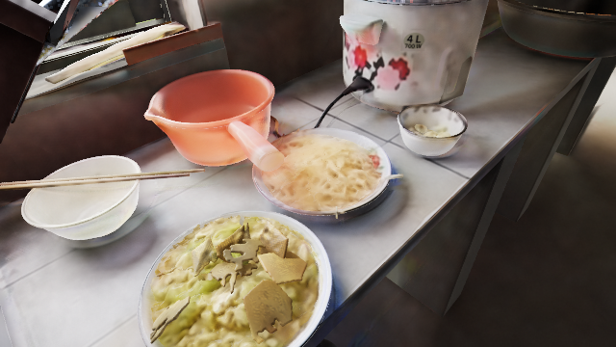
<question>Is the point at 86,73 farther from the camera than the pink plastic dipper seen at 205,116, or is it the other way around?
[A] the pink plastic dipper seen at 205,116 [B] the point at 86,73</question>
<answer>A</answer>
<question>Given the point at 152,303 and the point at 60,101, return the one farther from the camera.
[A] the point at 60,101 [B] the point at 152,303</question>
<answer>A</answer>
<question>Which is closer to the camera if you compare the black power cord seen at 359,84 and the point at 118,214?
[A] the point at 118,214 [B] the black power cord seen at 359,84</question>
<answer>A</answer>
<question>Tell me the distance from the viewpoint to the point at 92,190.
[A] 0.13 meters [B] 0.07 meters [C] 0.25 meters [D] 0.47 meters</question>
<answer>D</answer>
